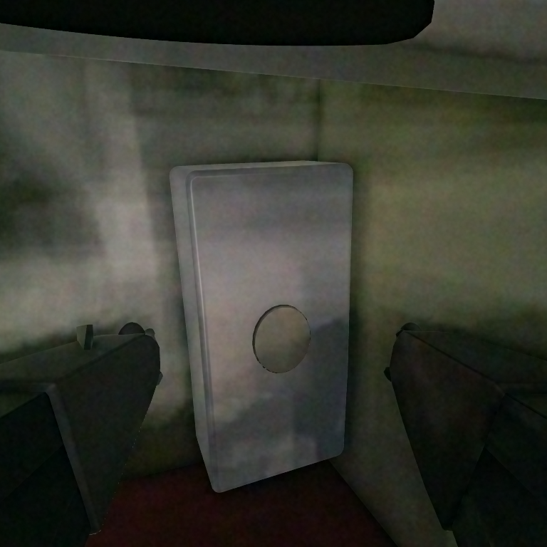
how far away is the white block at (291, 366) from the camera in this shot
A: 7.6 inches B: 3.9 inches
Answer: B
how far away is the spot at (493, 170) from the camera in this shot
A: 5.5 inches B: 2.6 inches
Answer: B
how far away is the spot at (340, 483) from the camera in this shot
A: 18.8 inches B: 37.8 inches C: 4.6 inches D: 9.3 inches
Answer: C
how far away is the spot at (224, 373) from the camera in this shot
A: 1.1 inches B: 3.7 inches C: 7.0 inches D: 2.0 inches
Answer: B
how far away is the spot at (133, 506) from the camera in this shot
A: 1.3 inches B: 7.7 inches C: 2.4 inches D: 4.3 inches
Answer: D
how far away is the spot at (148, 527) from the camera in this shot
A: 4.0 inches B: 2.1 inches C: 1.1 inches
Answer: A
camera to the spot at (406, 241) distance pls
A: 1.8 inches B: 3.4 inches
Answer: B
